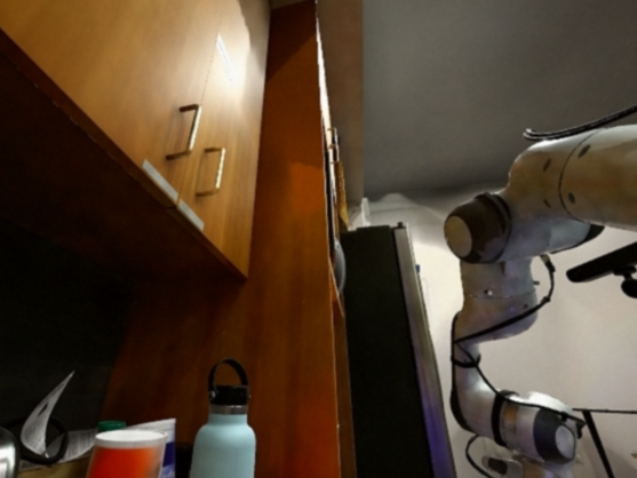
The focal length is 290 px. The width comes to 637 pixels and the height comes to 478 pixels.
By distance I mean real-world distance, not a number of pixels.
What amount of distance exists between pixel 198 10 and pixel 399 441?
1.278m

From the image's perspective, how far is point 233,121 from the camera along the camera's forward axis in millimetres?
643

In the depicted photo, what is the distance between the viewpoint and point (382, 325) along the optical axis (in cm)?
118.0

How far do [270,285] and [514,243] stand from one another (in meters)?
0.434

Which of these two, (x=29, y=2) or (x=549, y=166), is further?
(x=549, y=166)

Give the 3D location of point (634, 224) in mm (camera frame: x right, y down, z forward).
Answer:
(299, -15, 337)

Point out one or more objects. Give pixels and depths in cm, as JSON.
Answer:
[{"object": "fridge door", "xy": [435, 422], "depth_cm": 103.0}]

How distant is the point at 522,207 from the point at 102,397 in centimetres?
83.3

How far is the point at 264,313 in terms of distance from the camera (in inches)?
24.16

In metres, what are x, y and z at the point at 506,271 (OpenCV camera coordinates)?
(0.308, 0.054, 0.560)

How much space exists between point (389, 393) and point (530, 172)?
901mm

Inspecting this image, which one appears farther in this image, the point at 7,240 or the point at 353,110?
the point at 353,110

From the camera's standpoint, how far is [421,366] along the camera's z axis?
1.106 m

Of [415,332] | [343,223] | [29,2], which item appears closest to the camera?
[29,2]

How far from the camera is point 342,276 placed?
3.803ft

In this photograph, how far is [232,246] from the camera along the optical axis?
0.579 metres

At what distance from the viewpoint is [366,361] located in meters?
1.127

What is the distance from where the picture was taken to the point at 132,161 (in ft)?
0.988
